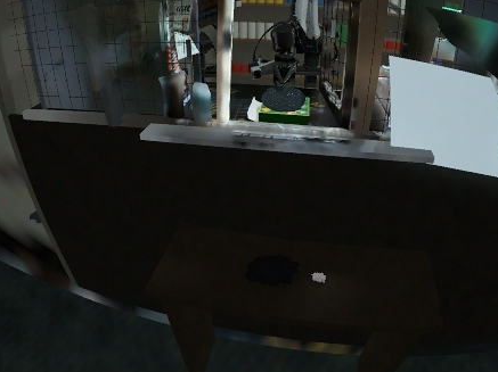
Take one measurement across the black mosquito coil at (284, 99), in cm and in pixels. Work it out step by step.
Real size ≈ 12.4 cm
Edge pixels: (261, 99), (305, 99)
Apparent size = 305 - 261 = 44 px
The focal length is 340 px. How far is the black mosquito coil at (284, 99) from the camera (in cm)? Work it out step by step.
Distance = focal length · real size / apparent size = 340 · 12.4 / 44 = 95.8 cm
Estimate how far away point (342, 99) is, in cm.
84.7
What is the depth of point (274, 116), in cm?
89.1
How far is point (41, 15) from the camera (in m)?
0.86
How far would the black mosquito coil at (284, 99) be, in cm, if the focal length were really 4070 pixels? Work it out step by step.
Distance = focal length · real size / apparent size = 4070 · 12.4 / 44 = 1147.0 cm
